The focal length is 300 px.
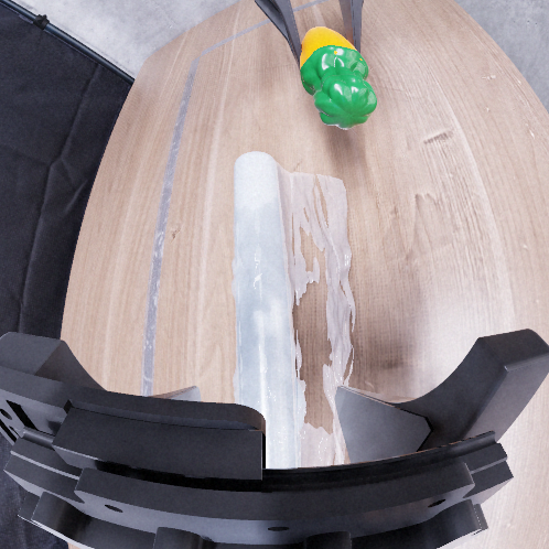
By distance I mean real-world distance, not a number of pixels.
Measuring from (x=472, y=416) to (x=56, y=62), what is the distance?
88.0 centimetres

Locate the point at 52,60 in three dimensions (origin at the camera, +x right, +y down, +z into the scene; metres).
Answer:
(-0.528, -0.515, 0.439)

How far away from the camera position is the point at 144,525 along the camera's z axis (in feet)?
0.091

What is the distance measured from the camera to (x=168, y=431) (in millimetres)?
34

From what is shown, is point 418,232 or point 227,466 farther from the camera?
point 418,232

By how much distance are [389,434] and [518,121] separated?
0.968 ft

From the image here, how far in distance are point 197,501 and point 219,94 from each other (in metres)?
0.486

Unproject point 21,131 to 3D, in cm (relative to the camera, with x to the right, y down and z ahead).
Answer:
(-49.0, -27.5, 38.2)

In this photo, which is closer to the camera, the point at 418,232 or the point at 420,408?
the point at 420,408

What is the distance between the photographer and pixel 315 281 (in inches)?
9.83

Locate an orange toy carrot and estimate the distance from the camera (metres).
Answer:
[327, 66], 0.129 metres

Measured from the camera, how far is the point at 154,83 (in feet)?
1.782

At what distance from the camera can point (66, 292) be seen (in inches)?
18.66

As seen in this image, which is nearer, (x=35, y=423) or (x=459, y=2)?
(x=35, y=423)

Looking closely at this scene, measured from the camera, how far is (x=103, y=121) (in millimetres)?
581

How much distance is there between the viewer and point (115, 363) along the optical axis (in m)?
0.340

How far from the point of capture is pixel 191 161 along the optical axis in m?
0.376

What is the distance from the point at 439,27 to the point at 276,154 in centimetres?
29.3
